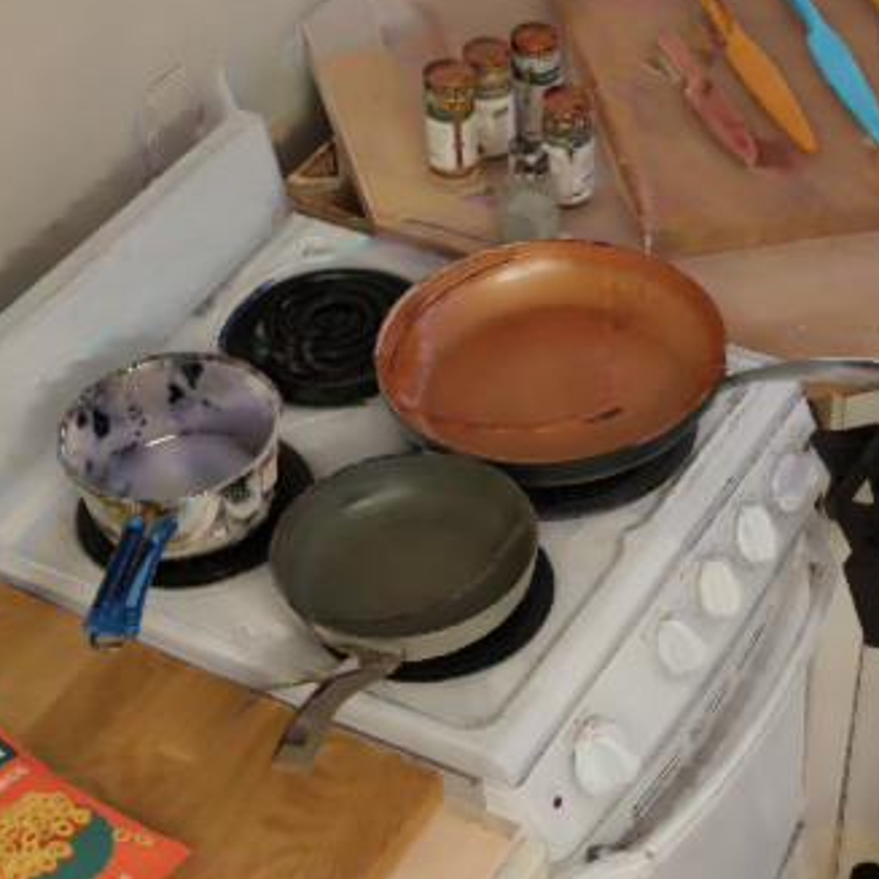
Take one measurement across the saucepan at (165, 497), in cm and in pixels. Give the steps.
Real size ≈ 14.7 cm
Edge pixels: (88, 510), (279, 479)
Apparent size = √((279 - 88)² + (510 - 479)²) = 193 px
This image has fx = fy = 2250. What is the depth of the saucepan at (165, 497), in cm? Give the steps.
Depth = focal length × real size / apparent size = 2250 × 14.7 / 193 = 171.4 cm
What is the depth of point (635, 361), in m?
1.930
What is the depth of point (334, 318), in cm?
198.3
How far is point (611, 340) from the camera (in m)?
1.951
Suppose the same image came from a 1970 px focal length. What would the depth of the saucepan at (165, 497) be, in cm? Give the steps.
Depth = focal length × real size / apparent size = 1970 × 14.7 / 193 = 150.0 cm
